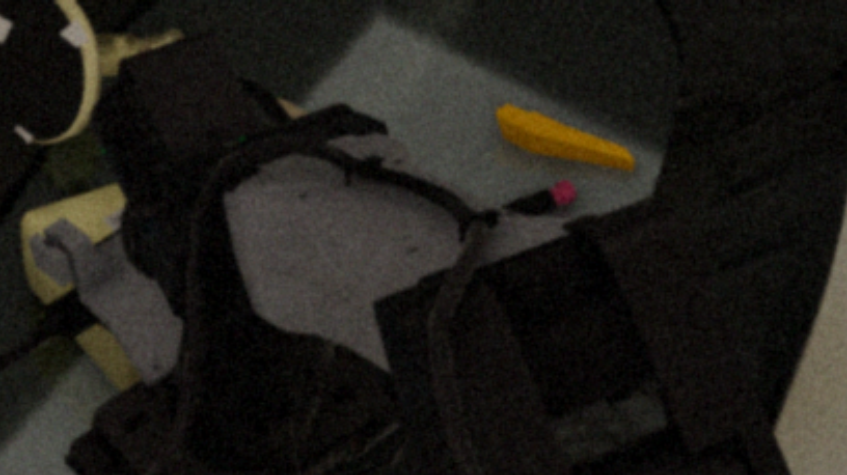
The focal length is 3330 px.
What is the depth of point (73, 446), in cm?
130.9
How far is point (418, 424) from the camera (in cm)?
95.4
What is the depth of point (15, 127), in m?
1.544
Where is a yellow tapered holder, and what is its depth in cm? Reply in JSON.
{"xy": [538, 133], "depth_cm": 154.2}
